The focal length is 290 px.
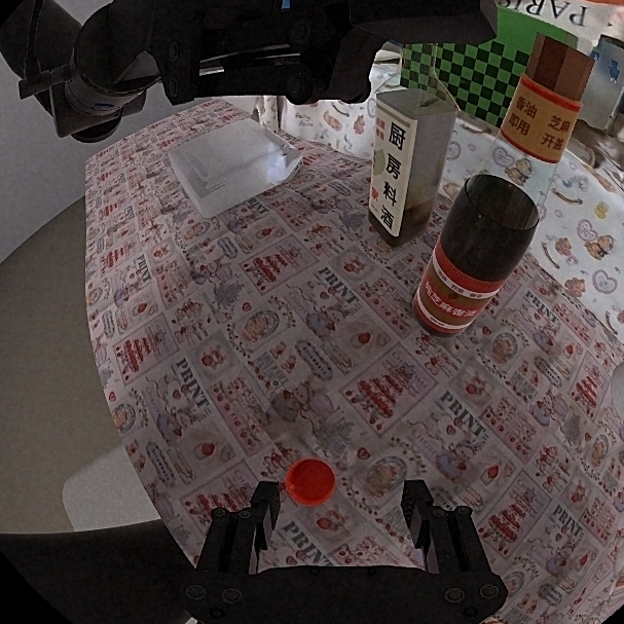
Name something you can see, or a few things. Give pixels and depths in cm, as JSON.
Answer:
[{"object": "clear cooking wine bottle", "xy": [407, 132], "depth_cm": 20.0}]

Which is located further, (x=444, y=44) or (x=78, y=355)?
(x=78, y=355)

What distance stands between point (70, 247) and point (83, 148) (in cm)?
56.9

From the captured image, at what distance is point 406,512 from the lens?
0.343 feet

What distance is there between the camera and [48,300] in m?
0.914

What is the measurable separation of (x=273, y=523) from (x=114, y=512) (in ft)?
1.698

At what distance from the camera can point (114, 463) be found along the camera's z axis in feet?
1.362

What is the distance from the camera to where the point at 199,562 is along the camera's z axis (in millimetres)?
66

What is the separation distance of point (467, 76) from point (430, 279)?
0.229 meters

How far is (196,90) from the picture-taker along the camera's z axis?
5.4 centimetres

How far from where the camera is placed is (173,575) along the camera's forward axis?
0.175 metres

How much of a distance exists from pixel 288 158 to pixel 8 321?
152.5 centimetres

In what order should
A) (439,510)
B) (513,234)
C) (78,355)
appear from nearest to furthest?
(439,510) < (513,234) < (78,355)

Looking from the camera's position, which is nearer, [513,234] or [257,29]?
[257,29]

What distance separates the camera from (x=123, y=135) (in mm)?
1191

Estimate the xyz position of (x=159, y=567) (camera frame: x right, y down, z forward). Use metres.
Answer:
(-0.142, 0.232, 0.170)

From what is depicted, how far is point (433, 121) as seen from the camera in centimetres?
19.4

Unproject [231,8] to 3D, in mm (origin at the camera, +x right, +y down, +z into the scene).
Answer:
(-21, -70, 41)
